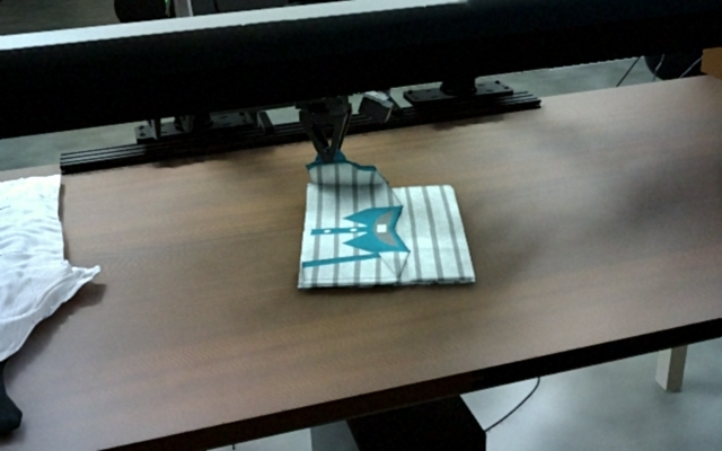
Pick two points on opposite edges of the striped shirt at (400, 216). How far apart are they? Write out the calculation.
Real span ≈ 21.7 cm
Endpoints: (305, 219), (460, 215)
Span in pixels = √((460 − 305)² + (219 − 215)²) = 155 px
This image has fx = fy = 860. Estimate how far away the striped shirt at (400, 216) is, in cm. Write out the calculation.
Depth = focal length × real span ÷ span in pixels = 860 × 21.7 ÷ 155 = 120.4 cm
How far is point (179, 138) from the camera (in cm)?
145.3
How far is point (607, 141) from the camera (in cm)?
146.1
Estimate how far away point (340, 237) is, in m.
1.16
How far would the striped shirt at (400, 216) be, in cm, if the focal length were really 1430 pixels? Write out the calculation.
Depth = focal length × real span ÷ span in pixels = 1430 × 21.7 ÷ 155 = 200.2 cm
